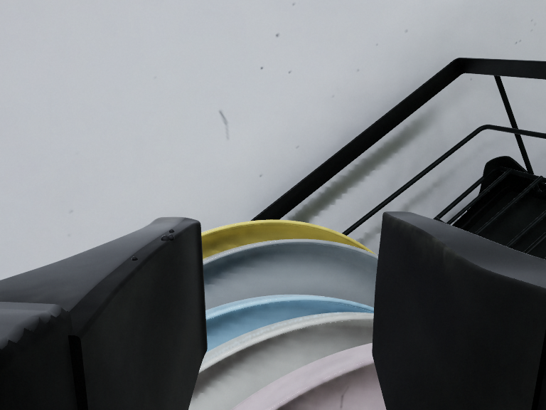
Input: Say the depth of the spot at pixel (311,184). In centimeters, please. Digits only.
Output: 38.2
Input: Checking: how far is the black dish rack at (394,117) from my camera right now in centimeters? Digits only.
Output: 39.2
Input: Of the two, the spot at pixel (66,23) and the spot at pixel (414,83), which one is farther back?
Output: spot at pixel (414,83)
Input: So how far away from us is the spot at pixel (320,329) in this picture in centimeters? Digits only.
Output: 18.5
Input: How far away from the viewer does the spot at pixel (343,77) sit in centimeters? Digits only.
Output: 41.0
